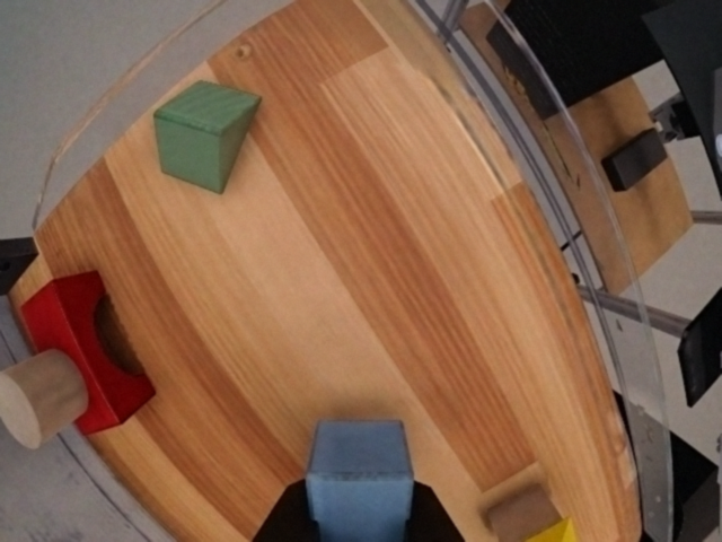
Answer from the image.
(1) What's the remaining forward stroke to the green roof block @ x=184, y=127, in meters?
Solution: Around 0.013 m forward.
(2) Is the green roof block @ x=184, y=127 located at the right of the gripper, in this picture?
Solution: no
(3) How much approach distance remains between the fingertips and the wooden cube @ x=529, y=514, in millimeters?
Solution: 15 mm along the approach axis.
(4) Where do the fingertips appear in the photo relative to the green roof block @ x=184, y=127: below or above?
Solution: In the photo, the fingertips are below the green roof block @ x=184, y=127.
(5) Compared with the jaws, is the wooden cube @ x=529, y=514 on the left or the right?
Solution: Right for the wooden cube @ x=529, y=514.
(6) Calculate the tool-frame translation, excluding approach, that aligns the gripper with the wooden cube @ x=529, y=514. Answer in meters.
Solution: It's 0.077 m right and 0.036 m down in the gripper's frame.
